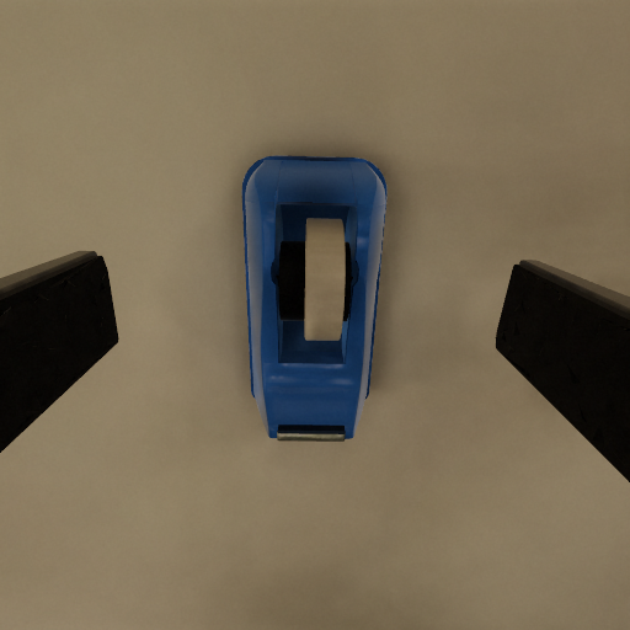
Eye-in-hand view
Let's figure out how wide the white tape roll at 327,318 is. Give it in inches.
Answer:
0.5 in
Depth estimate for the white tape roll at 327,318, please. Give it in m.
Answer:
0.113 m
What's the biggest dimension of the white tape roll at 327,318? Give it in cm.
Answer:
3.9 cm
